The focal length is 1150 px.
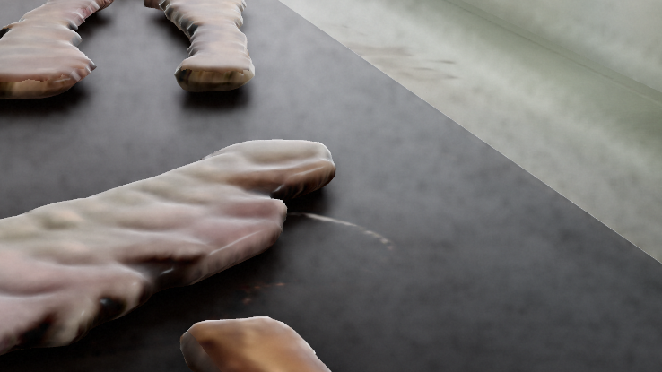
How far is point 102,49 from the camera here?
42.8 centimetres

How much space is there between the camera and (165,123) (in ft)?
1.14

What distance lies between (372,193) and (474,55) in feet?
0.64

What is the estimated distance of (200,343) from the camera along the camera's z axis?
20.0 centimetres

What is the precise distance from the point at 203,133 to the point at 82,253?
0.11 meters

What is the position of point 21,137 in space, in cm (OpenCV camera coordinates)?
(-8.9, -1.4, 32.9)

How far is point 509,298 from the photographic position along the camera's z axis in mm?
241

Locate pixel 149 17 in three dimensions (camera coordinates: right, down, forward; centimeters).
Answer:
(-7.6, -7.1, 48.3)

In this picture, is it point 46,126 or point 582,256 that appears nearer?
point 582,256

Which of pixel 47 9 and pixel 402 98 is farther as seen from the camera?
pixel 47 9

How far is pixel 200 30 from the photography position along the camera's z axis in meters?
0.43

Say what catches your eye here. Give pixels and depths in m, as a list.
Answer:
- bacon strip [209, 220]: 0.253 m

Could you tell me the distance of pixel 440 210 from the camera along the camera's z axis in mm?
287

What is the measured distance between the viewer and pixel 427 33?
0.51 metres

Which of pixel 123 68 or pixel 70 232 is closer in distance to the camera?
pixel 70 232

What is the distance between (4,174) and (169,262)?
0.280ft

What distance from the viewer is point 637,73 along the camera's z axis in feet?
1.47

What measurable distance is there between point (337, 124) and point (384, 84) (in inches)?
1.96
